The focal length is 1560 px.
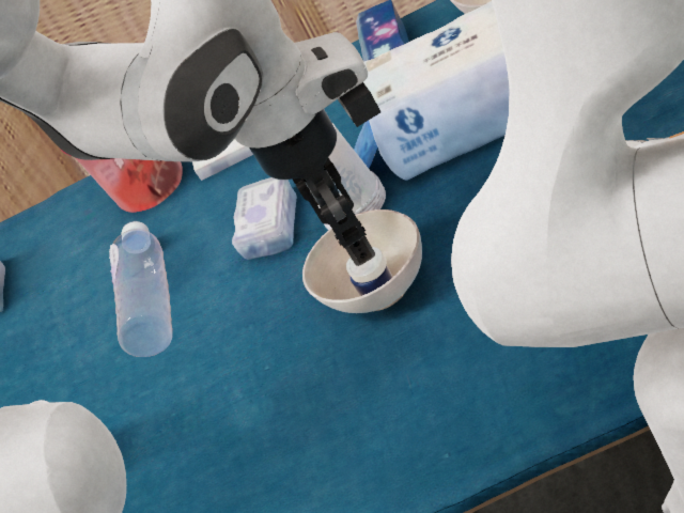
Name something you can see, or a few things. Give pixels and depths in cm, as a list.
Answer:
- white paper cup (362, 182): 158.9 cm
- clear plastic bottle (133, 274): 162.2 cm
- small box (254, 232): 162.5 cm

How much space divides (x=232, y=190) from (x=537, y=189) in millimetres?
890

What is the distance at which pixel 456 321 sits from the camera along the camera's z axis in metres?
1.45

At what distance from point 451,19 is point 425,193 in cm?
28.7

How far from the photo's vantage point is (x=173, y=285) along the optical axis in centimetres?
167.5

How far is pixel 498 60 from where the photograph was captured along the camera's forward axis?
5.106ft

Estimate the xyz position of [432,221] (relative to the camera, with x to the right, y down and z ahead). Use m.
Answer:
(0.090, -0.035, 1.565)

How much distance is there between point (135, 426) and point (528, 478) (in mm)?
427

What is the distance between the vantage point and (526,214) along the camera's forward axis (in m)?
0.90

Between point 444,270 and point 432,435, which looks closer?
point 432,435

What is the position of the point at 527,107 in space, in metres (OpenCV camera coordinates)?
(0.105, -0.084, 0.884)

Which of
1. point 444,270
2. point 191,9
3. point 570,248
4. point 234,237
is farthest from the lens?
point 234,237

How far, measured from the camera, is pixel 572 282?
0.90 m

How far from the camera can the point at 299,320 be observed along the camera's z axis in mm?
1549

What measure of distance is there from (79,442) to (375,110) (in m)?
0.49

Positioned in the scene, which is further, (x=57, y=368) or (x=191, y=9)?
(x=57, y=368)

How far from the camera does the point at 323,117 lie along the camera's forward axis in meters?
1.38

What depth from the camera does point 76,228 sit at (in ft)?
6.00
